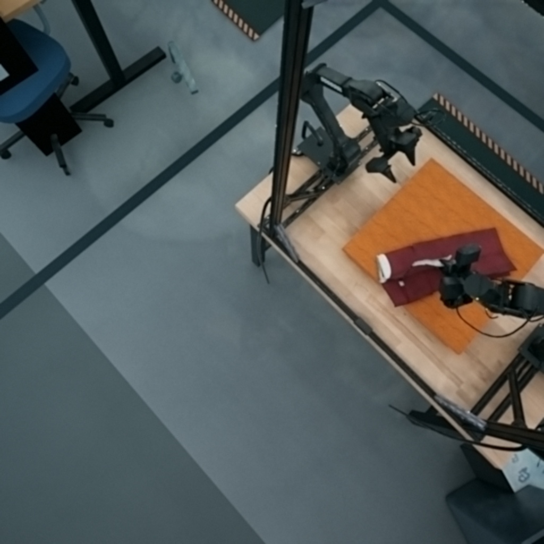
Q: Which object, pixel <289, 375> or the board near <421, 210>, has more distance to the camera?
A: pixel <289, 375>
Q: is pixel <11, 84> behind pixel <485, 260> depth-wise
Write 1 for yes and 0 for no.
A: 1
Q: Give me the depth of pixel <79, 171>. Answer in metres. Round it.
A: 2.2 meters
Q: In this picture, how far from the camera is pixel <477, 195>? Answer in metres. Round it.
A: 1.4 meters
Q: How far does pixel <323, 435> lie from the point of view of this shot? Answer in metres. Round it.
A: 1.9 meters
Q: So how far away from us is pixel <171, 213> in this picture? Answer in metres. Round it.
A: 2.2 meters
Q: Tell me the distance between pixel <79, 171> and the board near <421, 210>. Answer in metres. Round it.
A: 1.9 meters
